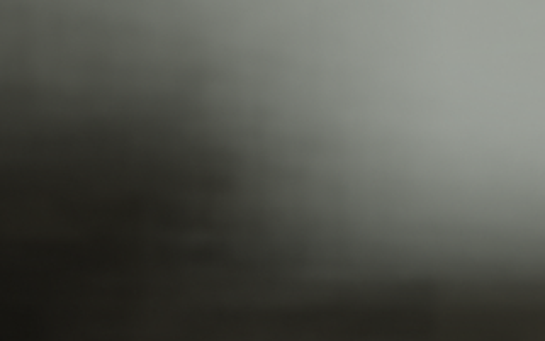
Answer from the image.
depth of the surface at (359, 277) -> Approx. 0.158 m
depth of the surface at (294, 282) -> Approx. 0.158 m
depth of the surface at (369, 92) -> Approx. 0.151 m
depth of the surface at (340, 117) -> Approx. 0.152 m
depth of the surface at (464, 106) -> Approx. 0.151 m
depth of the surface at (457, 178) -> Approx. 0.153 m
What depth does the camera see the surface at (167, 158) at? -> Approx. 0.155 m
